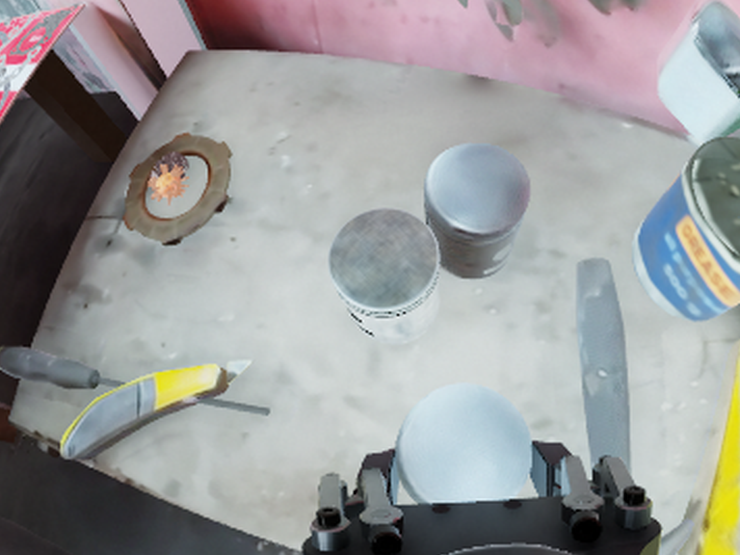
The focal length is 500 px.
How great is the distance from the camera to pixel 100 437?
0.290m

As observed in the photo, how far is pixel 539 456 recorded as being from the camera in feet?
0.570

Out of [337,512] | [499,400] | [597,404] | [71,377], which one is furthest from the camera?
[71,377]

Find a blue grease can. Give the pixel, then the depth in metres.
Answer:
(695, 227), 0.220 metres

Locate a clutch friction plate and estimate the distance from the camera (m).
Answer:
(192, 223), 0.353 m

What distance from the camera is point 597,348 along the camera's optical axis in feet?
0.851

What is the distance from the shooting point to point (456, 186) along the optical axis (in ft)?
0.865

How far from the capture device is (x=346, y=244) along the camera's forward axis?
0.253 m

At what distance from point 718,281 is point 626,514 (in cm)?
19.0

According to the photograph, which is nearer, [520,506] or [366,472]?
[520,506]

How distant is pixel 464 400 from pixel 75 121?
513mm

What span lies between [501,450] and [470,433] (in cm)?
1.5

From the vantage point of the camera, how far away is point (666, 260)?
25.8 cm

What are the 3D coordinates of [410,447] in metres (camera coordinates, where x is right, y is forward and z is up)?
(0.016, 0.198, -0.070)

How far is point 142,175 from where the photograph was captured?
0.379m

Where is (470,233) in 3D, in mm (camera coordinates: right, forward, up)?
(52, 256, 23)

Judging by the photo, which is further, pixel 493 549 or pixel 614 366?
pixel 614 366

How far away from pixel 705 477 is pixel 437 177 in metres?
0.238

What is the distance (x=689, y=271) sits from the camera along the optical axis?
24.2 centimetres

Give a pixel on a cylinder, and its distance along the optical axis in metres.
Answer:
[368,262], 0.245 metres
